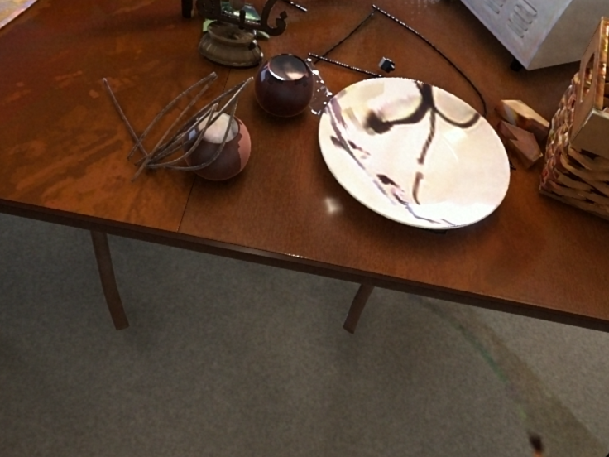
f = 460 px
The distance between the lens and the white plate at column 409, row 144 is 22.2 inches.
The straight-line distance between the dark burgundy round container at column 289, row 90 and the white plate at column 409, row 144 is 6.4 inches.
The segment joining the spot at pixel column 339, row 237 and the spot at pixel column 109, row 408 has a length of 33.4 inches.
Relative to the camera, the wooden block at column 526, row 118 sits at a depth of 23.9 inches.
The spot at pixel column 586, row 271 sits 20.2 inches from the camera.
Judging by eye, the sticks at column 210, row 112 are 16.7 inches from the camera.
Looking through the camera, the dark burgundy round container at column 289, row 90 is about 20.3 inches away.
